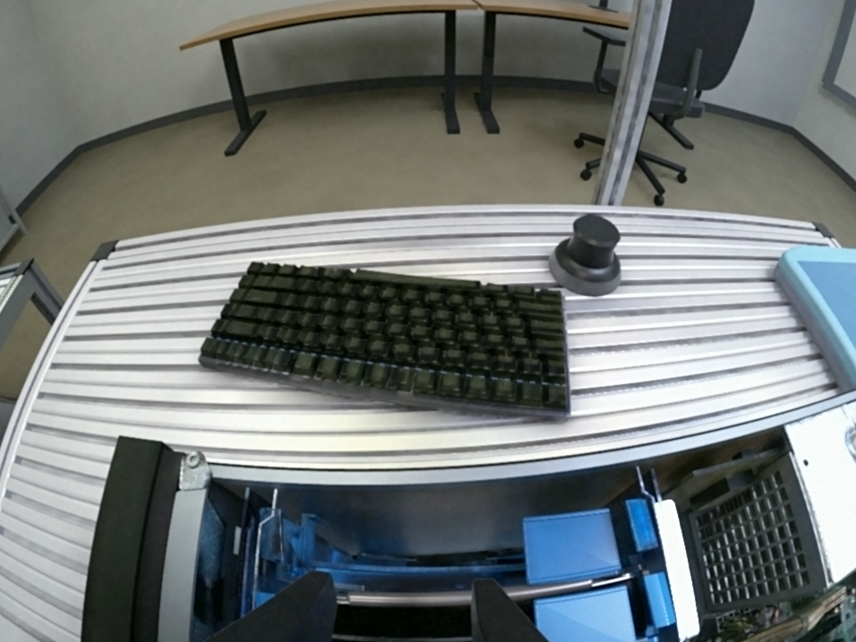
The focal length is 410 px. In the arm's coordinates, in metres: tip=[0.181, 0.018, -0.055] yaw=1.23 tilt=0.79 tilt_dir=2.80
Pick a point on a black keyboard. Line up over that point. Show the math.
Black keyboard: pixel (492, 344)
Going straight down, the gripper lands at: (413, 597)
Offset right in the image ≈ 0.043 m
Offset up in the image ≈ 0.183 m
Image right, in the arm's axes = (cos(yaw), sin(yaw)) = (cos(1.23), sin(1.23)) = (0.334, 0.942)
Image up, in the arm's axes = (-sin(yaw), cos(yaw)) = (-0.942, 0.334)
Move = offset right × image right + offset up × image up = 0.043 × (0.334, 0.942) + 0.183 × (-0.942, 0.334) = (-0.158, 0.102) m
New position = tip + move = (0.181, 0.018) + (-0.158, 0.102) = (0.023, 0.120) m
Length of the move = √((-0.158)² + 0.102²) = 0.188 m
Lined up before moving (within 0.02 m)? 0.188 ≥ 0.02, so no
